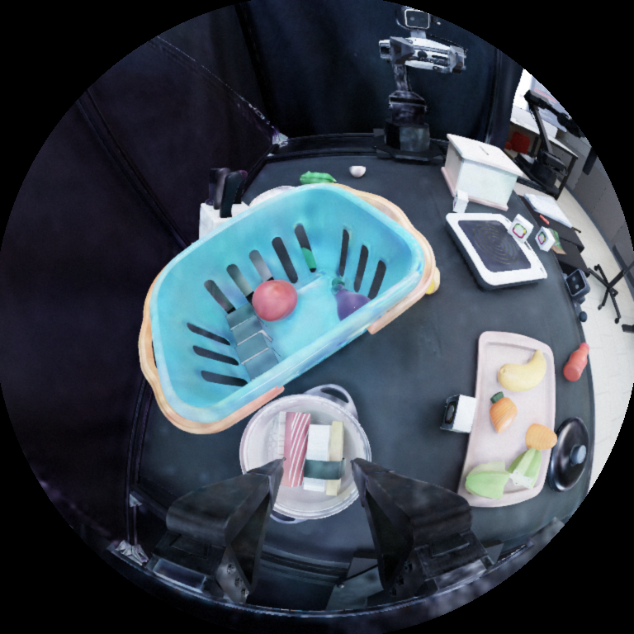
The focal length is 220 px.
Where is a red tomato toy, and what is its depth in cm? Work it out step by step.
Position in the image: (271, 302)
Endpoints: (251, 300), (298, 300)
Apparent span = 298 - 251 = 47 px
True span ≈ 5.8 cm
Distance = focal length · true span / apparent span = 220 · 5.8 / 47 = 27.1 cm
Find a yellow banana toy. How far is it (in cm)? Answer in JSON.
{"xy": [513, 375], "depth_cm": 18.1}
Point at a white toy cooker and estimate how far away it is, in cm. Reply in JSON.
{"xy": [489, 265], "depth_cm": 25.1}
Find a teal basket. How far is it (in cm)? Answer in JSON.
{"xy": [183, 277], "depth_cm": 21.9}
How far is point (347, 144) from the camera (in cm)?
56.2
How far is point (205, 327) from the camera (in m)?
0.250
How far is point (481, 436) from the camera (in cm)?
18.4
